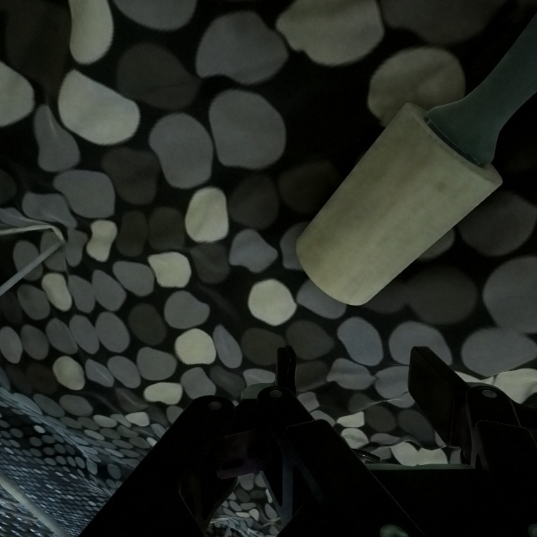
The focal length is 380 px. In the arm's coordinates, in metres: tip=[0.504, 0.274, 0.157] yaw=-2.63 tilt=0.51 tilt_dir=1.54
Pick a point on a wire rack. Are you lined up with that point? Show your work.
Wire rack: at (4, 480)
Spot straight below the gripper: (363, 276)
Gap right in the image ≈ -0.251 m
Gap up in the image ≈ -0.188 m
Image right, in the arm's axes = (cos(yaw), sin(yaw)) = (cos(-2.63), sin(-2.63)) = (-0.872, -0.490)
Image up, in the arm's axes = (-sin(yaw), cos(yaw)) = (0.490, -0.872)
Move = gap right × image right + gap up × image up = -0.251 × (-0.872, -0.490) + (-0.188) × (0.490, -0.872) = (0.127, 0.287) m
Target = tip + move = (0.504, 0.274) + (0.127, 0.287) = (0.631, 0.561) m
Distance to move = √(0.127² + 0.287²) = 0.314 m
Lined up (within 0.02 m)? 0.314 ≥ 0.02, so no
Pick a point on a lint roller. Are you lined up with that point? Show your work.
Lint roller: at (442, 154)
Spot straight below the gripper: (363, 276)
Gap right in the image ≈ 0.023 m
Gap up in the image ≈ 0.072 m
Image right, in the arm's axes = (cos(yaw), sin(yaw)) = (cos(-2.63), sin(-2.63)) = (-0.872, -0.490)
Image up, in the arm's axes = (-sin(yaw), cos(yaw)) = (0.490, -0.872)
Move = gap right × image right + gap up × image up = 0.023 × (-0.872, -0.490) + 0.072 × (0.490, -0.872) = (0.015, -0.074) m
Target = tip + move = (0.504, 0.274) + (0.015, -0.074) = (0.519, 0.200) m
Distance to move = √(0.015² + (-0.074)²) = 0.076 m
Lined up (within 0.02 m)? 0.076 ≥ 0.02, so no
